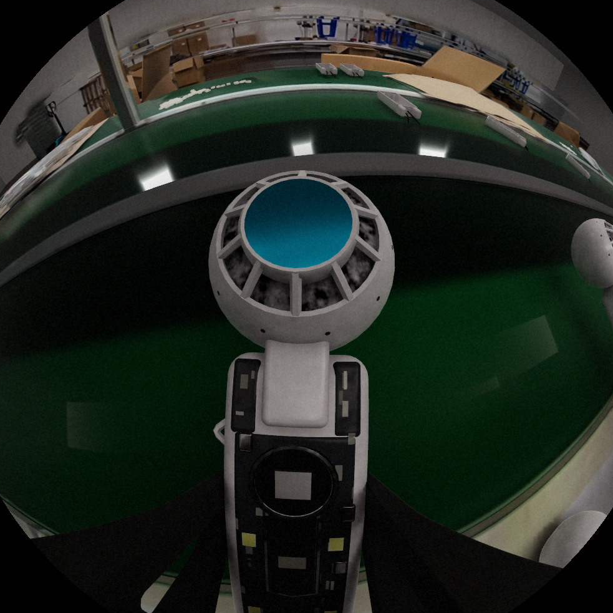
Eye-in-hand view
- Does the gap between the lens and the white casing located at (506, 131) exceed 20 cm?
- Yes.
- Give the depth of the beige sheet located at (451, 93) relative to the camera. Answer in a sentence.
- Relative to the camera, the beige sheet located at (451, 93) sits at a depth of 45 cm.
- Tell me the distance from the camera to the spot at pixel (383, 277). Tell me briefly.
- The depth of the spot at pixel (383, 277) is 7 cm.
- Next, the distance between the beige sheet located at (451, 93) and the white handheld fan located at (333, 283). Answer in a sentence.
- The segment joining the beige sheet located at (451, 93) and the white handheld fan located at (333, 283) has a length of 84 cm.
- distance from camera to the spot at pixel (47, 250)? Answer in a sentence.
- Looking through the camera, the spot at pixel (47, 250) is about 20 cm away.
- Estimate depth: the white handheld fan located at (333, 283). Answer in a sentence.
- The camera is separated from the white handheld fan located at (333, 283) by 6 cm.
